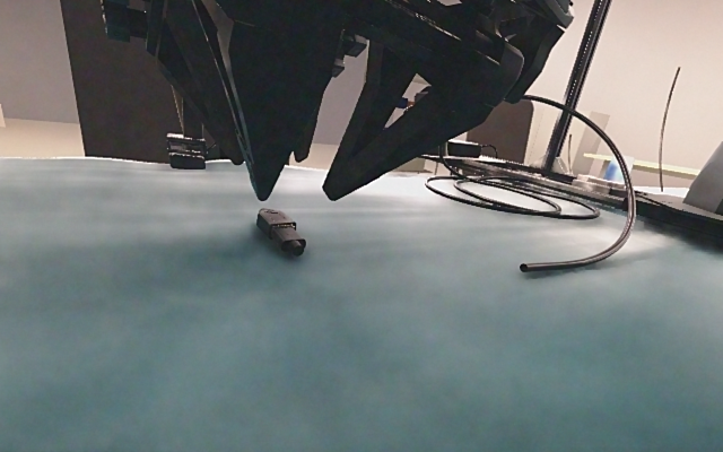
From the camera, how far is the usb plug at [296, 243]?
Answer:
About 0.173m.
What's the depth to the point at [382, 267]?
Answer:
About 0.175m.
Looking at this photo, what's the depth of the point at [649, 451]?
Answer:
About 0.089m.
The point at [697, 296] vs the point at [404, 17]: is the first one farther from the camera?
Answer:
Yes.
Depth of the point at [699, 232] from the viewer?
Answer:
About 0.340m.
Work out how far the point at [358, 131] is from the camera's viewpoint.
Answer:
About 0.147m.
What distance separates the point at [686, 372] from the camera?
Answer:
About 0.123m.
